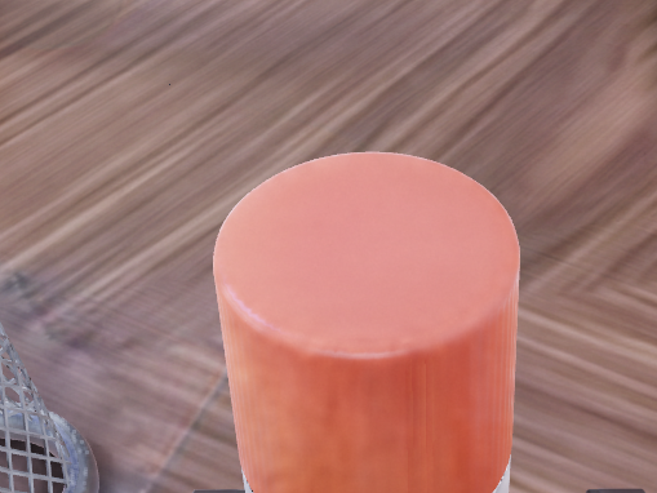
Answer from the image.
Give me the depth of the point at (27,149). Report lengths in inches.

12.1 in

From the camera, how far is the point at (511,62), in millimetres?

322 mm

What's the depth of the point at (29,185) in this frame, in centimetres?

29.7 cm

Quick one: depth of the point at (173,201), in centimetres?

29.0 cm

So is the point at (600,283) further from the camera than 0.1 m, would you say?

Yes

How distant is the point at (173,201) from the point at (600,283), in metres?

0.090 m

